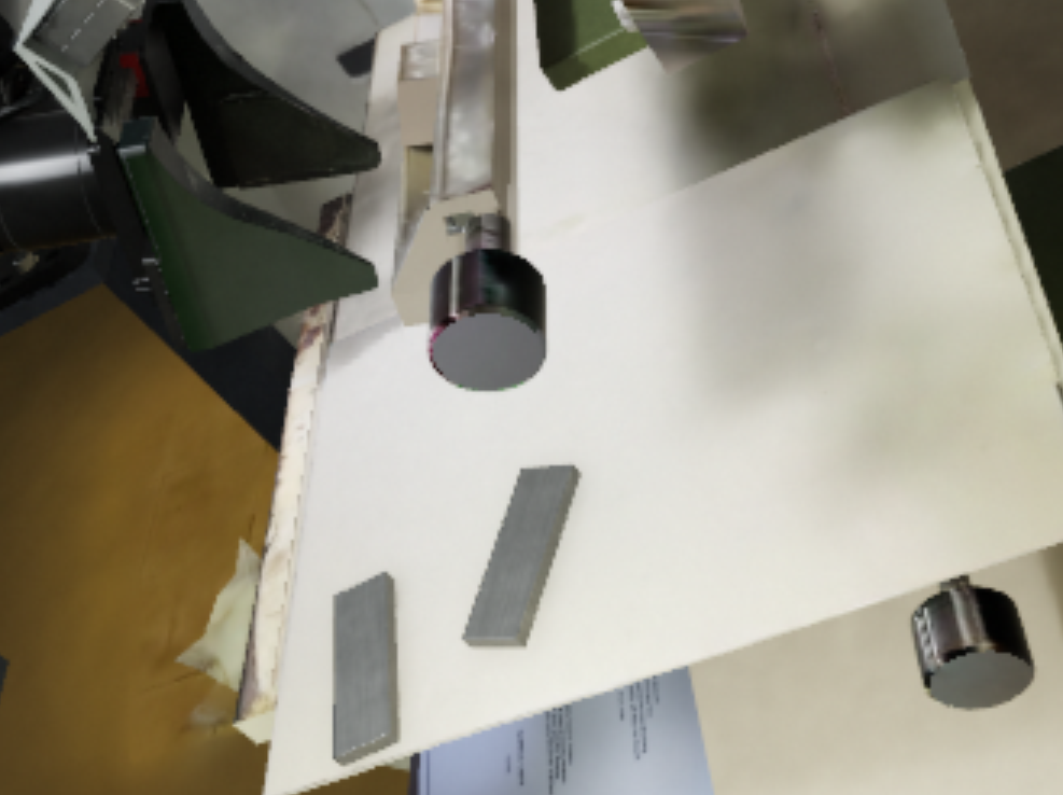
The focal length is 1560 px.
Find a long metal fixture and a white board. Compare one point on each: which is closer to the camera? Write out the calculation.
Long metal fixture: pixel (492, 331), depth: about 40.8 cm
White board: pixel (767, 360), depth: about 55.1 cm
Compare the depths: 40.8 < 55.1
Closer: long metal fixture
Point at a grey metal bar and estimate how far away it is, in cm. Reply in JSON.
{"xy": [363, 618], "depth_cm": 56.2}
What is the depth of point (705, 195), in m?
0.632
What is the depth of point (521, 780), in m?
0.927
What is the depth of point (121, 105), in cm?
62.5
